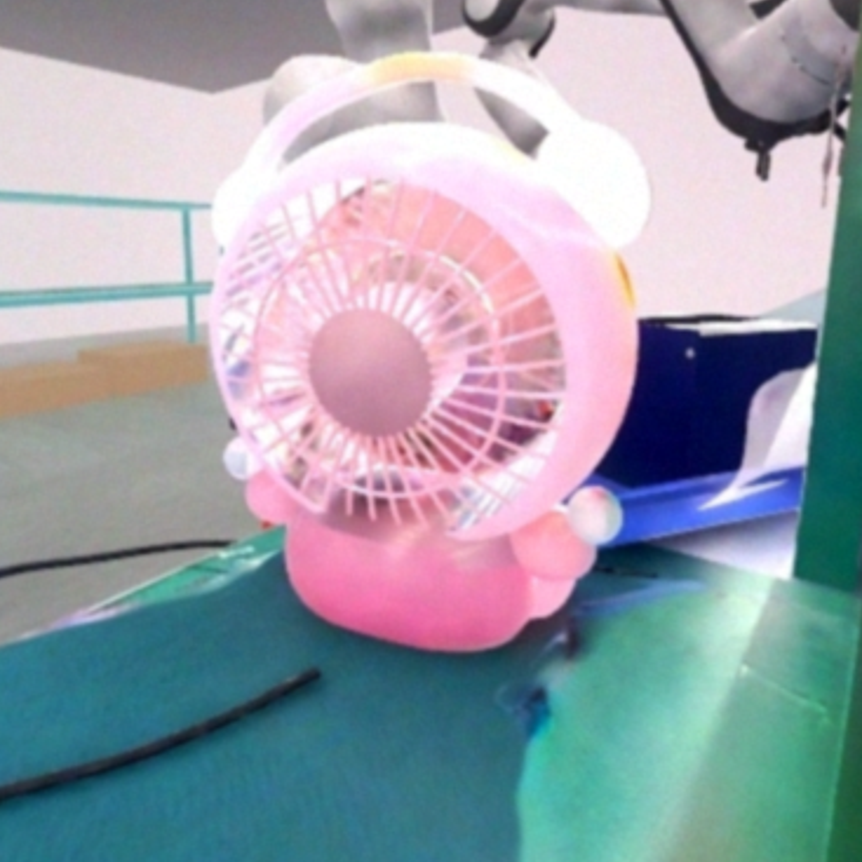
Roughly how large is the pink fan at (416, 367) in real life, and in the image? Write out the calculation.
Real span ≈ 29.0 cm
Edges: (390, 640), (447, 52)
Span in pixels = √((447 − 390)² + (640 − 52)²) = 591 px
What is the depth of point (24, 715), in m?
0.298
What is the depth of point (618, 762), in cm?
26.7
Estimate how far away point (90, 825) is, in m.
0.240
